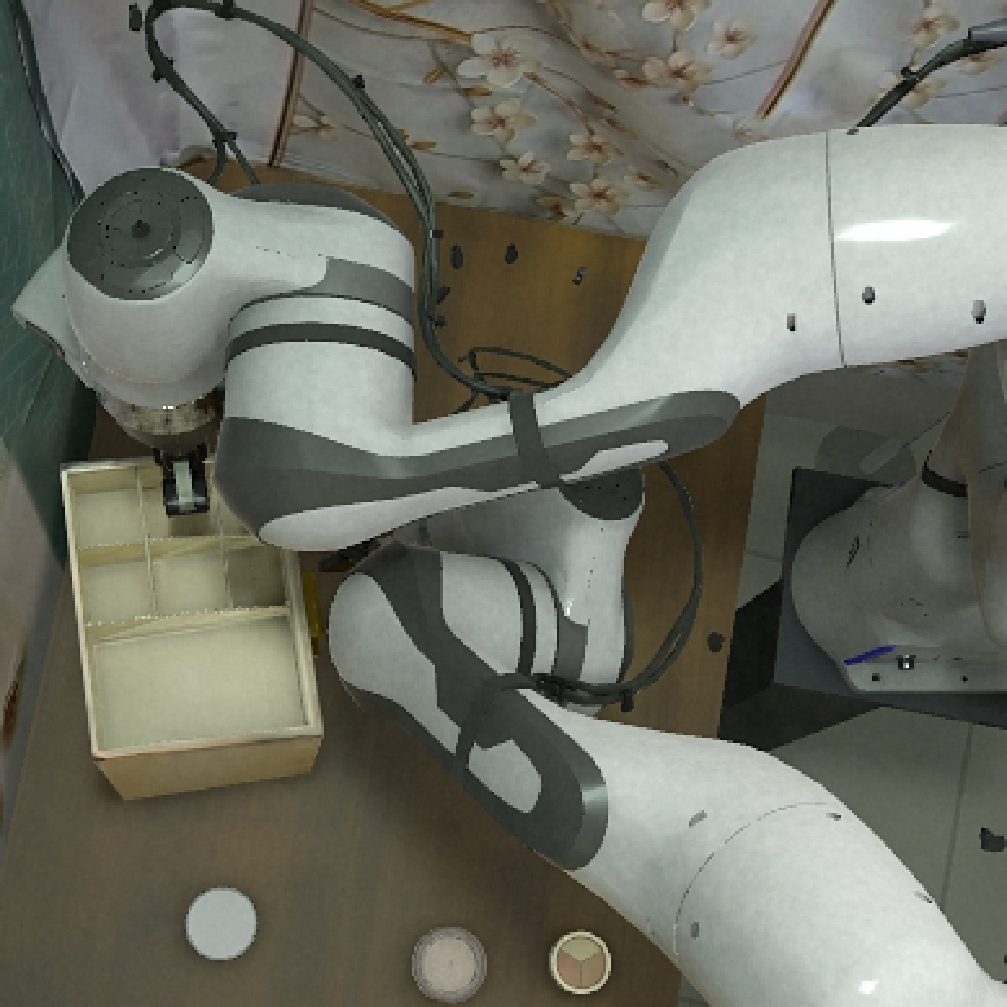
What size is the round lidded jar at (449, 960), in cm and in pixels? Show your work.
Real size ≈ 5.8 cm
Endpoints: (449, 926), (449, 1001)
Size in the image = 1001 − 926 = 75 px
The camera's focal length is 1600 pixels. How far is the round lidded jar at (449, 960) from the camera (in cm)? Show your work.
Depth = focal length × real size ÷ size in the image = 1600 × 5.8 ÷ 75 = 123.7 cm
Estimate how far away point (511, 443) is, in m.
0.750
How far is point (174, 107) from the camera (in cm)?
136.9
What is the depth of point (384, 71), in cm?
126.8
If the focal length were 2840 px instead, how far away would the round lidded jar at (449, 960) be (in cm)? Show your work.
Depth = focal length × real size ÷ size in the image = 2840 × 5.8 ÷ 75 = 219.6 cm
